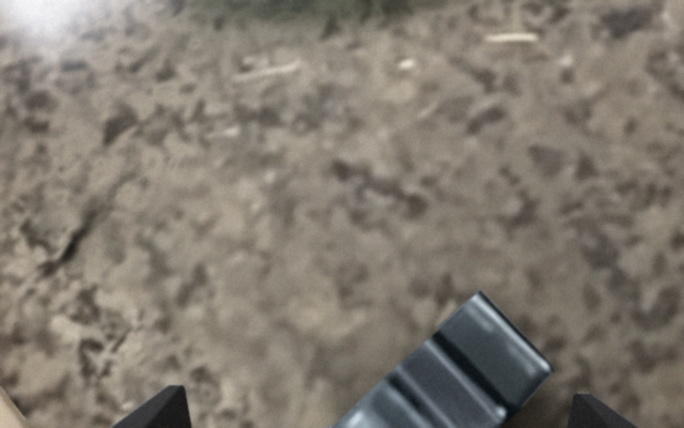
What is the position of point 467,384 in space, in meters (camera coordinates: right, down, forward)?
(0.027, 0.037, 0.124)

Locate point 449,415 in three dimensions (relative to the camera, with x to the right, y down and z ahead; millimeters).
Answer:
(24, 45, 127)

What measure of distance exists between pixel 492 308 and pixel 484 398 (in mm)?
20

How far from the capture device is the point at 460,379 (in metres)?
0.125

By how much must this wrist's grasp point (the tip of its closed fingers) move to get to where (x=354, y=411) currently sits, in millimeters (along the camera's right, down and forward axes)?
(-4, 6, 18)

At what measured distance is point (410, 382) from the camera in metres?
0.130

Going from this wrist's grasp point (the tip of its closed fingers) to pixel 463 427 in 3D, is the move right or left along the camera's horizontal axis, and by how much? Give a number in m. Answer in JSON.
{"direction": "right", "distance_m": 0.020}

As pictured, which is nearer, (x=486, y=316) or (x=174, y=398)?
(x=174, y=398)

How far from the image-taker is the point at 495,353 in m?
0.126

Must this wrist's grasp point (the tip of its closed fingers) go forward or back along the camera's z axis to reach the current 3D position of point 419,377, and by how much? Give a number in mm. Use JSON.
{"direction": "forward", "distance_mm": 20}

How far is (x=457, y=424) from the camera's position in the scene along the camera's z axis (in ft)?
0.414

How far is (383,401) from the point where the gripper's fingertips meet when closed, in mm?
21

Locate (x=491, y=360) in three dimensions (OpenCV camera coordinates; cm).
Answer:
(3.3, 3.2, 12.5)

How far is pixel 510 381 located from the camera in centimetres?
12.4

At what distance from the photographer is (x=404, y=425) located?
5.04 inches

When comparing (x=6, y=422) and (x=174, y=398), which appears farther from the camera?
(x=6, y=422)

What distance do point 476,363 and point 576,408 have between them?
0.083 feet

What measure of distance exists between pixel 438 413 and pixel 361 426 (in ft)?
0.058

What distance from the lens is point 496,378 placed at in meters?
0.124

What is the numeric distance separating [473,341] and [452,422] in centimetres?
1.9

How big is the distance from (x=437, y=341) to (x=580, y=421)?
0.112 ft

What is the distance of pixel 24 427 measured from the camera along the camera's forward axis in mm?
139

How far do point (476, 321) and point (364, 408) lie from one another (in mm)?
32

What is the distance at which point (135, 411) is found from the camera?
9.4 centimetres
